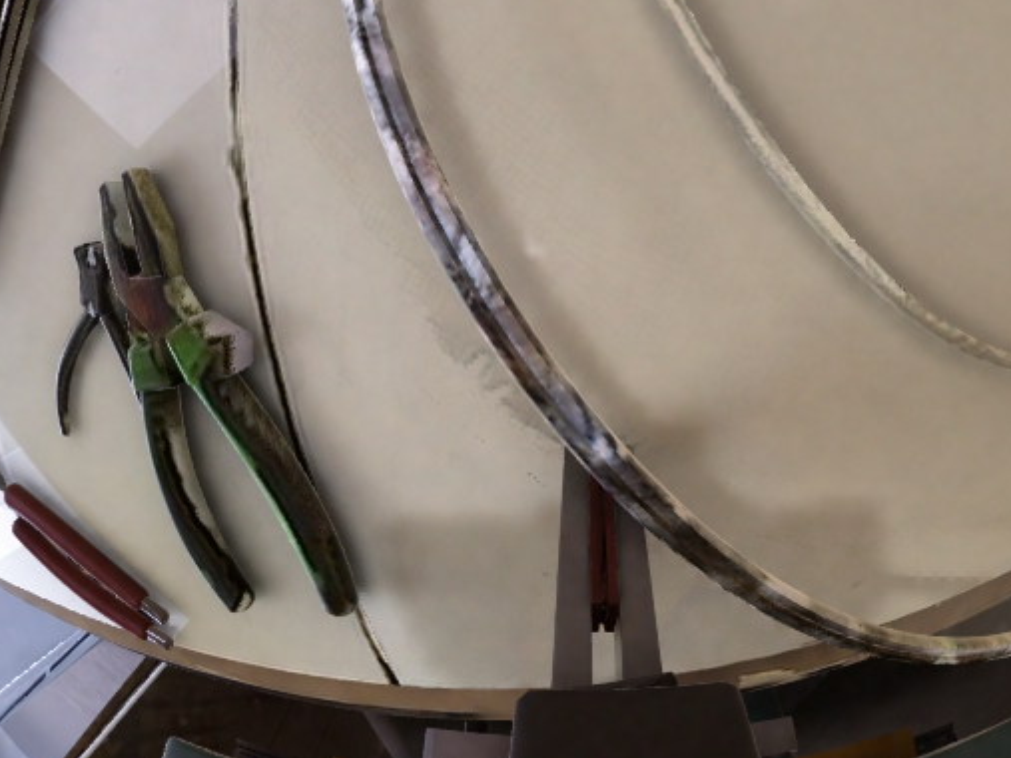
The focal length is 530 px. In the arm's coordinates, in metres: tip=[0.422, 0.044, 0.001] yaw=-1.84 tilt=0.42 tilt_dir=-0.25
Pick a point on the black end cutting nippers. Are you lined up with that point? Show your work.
Black end cutting nippers: at (96, 294)
Spot straight below the gripper: (595, 440)
Error right in the image ~ -0.166 m
Error up in the image ~ 0.044 m
Image right, in the arm's axes = (cos(yaw), sin(yaw)) = (cos(-1.84), sin(-1.84)) = (-0.266, -0.964)
Image up, in the arm's axes = (-sin(yaw), cos(yaw)) = (0.964, -0.266)
Move = error right * image right + error up * image up = -0.166 * (-0.266, -0.964) + 0.044 * (0.964, -0.266) = (0.087, 0.148) m
Target = tip + move = (0.422, 0.044) + (0.087, 0.148) = (0.509, 0.192) m
Length of the move = sqrt(0.087**2 + 0.148**2) = 0.172 m
Lined up (within 0.02 m)? 0.172 >= 0.02, so no
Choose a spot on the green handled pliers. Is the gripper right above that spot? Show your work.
Green handled pliers: at (144, 238)
Spot straight below the gripper: (595, 440)
Error right in the image ~ -0.133 m
Error up in the image ~ 0.061 m
Image right, in the arm's axes = (cos(yaw), sin(yaw)) = (cos(-1.84), sin(-1.84)) = (-0.266, -0.964)
Image up, in the arm's axes = (-sin(yaw), cos(yaw)) = (0.964, -0.266)
Move = error right * image right + error up * image up = -0.133 * (-0.266, -0.964) + 0.061 * (0.964, -0.266) = (0.094, 0.112) m
Target = tip + move = (0.422, 0.044) + (0.094, 0.112) = (0.516, 0.156) m
Length of the move = sqrt(0.094**2 + 0.112**2) = 0.146 m
Lined up (within 0.02 m)? 0.146 >= 0.02, so no
